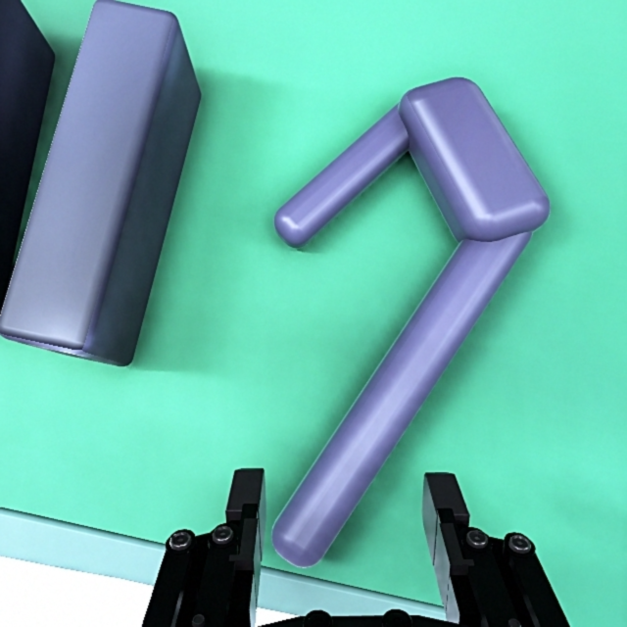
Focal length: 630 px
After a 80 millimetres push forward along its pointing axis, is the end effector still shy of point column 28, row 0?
yes
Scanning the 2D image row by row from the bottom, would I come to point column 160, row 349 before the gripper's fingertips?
no
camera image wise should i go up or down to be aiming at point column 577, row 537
down
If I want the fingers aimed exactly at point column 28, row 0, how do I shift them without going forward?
146 millimetres left; 137 millimetres up
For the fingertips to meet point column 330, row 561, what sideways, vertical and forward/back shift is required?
1 millimetre left; 87 millimetres down; 62 millimetres forward
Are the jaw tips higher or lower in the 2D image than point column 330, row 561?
higher
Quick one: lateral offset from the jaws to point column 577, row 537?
107 millimetres right
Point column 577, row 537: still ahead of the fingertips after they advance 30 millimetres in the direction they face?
yes
